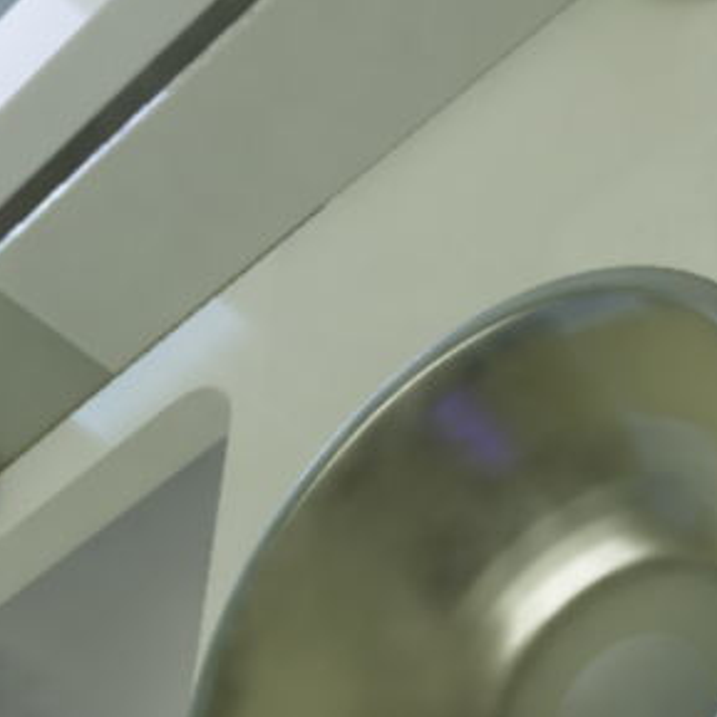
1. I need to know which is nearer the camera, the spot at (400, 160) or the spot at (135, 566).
spot at (400, 160)
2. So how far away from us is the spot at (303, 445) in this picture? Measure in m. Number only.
0.569
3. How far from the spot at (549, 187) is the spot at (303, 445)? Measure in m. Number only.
0.165
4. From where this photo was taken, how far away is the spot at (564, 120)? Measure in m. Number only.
0.580
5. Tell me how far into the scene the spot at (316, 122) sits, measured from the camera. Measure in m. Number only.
0.705
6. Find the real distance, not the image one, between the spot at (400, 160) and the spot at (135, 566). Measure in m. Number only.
0.326
